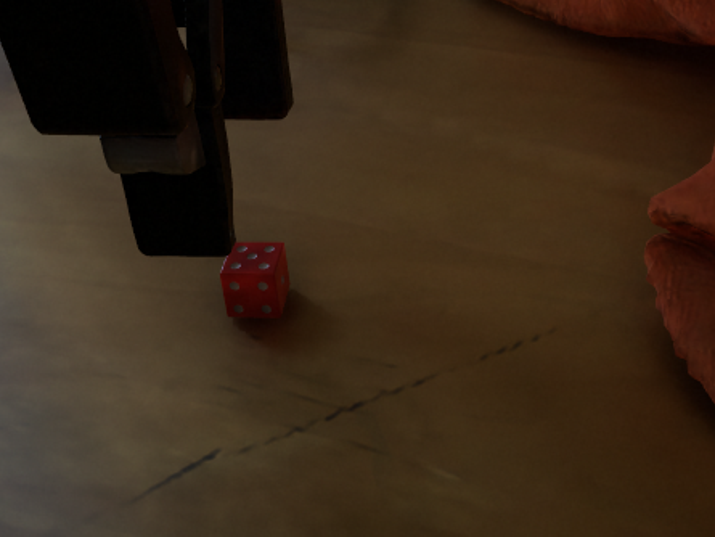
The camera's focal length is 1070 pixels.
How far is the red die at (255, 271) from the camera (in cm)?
27.5
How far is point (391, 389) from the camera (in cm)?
24.9
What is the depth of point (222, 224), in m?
0.227
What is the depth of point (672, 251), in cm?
25.3
